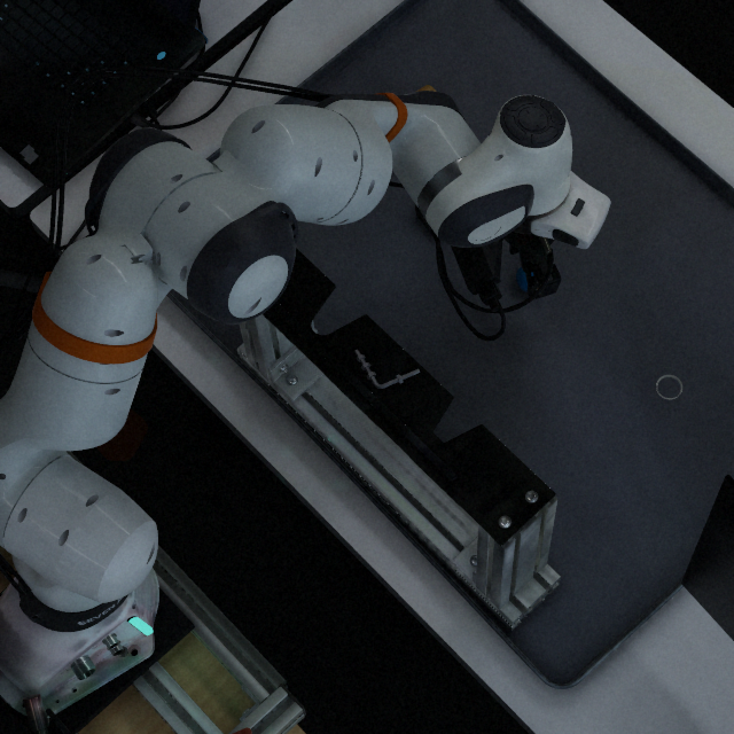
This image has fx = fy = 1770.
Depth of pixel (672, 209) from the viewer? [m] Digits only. 2.25
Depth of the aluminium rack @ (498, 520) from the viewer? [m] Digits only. 1.82
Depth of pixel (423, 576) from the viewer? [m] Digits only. 2.08
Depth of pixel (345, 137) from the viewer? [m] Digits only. 1.66
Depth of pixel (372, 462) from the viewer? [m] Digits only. 2.11
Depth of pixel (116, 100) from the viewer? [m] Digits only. 2.31
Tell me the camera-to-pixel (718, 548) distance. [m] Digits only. 1.80
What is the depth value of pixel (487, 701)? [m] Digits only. 2.71
